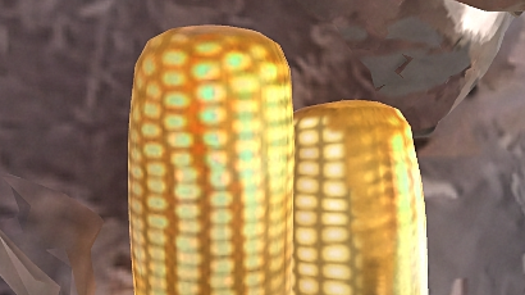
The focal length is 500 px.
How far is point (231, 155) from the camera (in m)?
0.14
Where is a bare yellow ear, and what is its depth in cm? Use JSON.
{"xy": [226, 255], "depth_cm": 14.7}
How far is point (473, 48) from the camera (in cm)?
22.8
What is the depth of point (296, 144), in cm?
18.4
